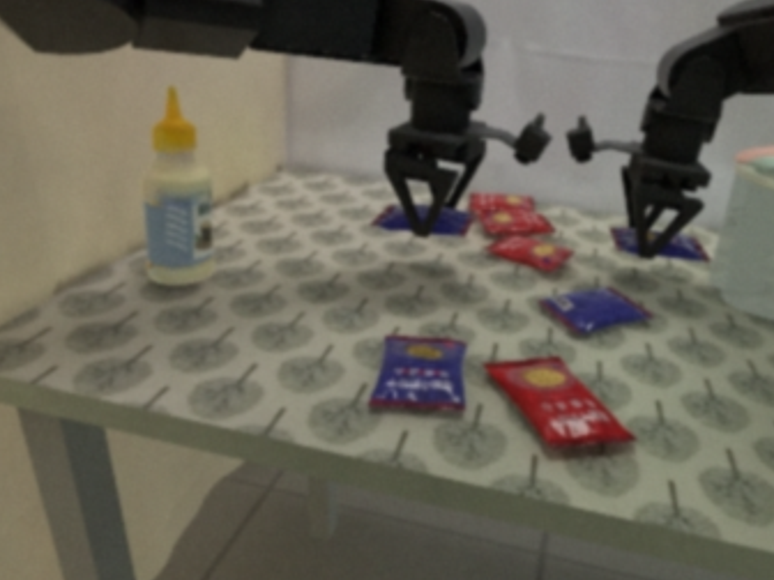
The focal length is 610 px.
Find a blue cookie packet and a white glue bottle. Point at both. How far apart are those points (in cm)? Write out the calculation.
Blue cookie packet: at (597, 309), depth ≈ 58.0 cm
White glue bottle: at (178, 233), depth ≈ 56.2 cm
Gap in the image plane ≈ 39.7 cm
Depth gap = 58.0 − 56.2 = 1.8 cm
Distance = √(gap in the image plane² + depth gap²) = √(39.7² + 1.8²) = 39.7 cm
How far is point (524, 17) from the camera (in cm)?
85.6
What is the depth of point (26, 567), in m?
0.583
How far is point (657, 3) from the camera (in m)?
0.807
